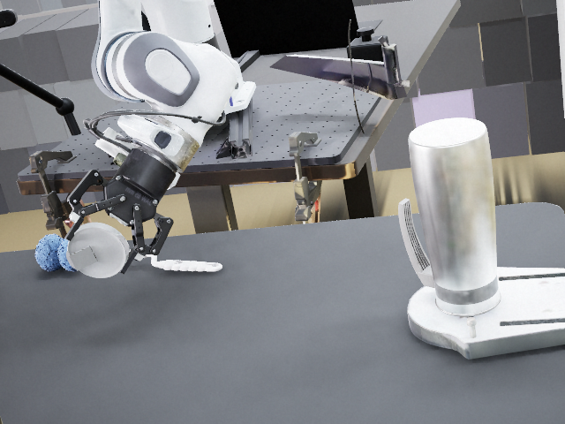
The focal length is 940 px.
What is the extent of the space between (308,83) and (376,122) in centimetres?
33.3

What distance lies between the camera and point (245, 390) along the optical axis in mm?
1152

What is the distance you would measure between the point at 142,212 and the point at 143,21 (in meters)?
0.525

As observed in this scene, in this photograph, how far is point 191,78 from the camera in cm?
132.2

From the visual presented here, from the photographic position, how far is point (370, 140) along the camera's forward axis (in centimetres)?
166.6

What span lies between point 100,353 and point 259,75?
103.2cm

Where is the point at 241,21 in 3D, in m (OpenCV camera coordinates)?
(-0.100, -0.465, 2.303)

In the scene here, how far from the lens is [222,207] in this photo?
1.796 m

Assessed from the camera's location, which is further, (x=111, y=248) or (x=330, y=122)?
(x=330, y=122)

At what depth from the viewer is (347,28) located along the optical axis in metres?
2.244

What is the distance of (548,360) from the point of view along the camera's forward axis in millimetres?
1091

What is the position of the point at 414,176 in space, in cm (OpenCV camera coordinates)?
(15.6, -4.2, 111.8)

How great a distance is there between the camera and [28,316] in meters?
1.453

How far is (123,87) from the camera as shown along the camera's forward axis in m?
1.333

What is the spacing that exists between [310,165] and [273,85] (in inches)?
20.43

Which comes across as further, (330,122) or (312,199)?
(330,122)

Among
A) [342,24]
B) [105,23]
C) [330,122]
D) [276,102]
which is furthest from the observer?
[342,24]
